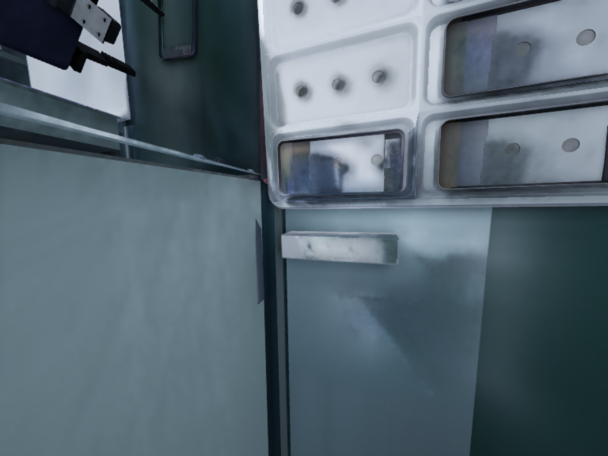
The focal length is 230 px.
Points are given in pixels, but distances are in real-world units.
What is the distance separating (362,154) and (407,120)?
62mm

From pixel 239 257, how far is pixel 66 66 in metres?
0.304

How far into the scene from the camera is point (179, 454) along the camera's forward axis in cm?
23.2

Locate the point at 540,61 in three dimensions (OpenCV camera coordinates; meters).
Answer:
(0.235, -0.166, 0.224)

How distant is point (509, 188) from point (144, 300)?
381 millimetres

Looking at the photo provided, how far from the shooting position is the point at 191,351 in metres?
0.242

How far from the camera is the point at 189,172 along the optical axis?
23.1cm

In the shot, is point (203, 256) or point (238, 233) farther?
point (238, 233)

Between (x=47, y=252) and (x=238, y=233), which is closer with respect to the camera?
(x=47, y=252)

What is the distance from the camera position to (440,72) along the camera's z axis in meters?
0.251

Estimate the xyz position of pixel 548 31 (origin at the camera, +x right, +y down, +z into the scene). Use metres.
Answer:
(0.238, -0.191, 0.219)

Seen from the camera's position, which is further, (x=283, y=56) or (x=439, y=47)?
(x=283, y=56)

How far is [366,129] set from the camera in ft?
0.934

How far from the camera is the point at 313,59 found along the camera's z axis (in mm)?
292

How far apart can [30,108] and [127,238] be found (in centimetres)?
37.0

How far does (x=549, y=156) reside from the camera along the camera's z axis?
0.233 m

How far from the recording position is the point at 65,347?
14.4 cm
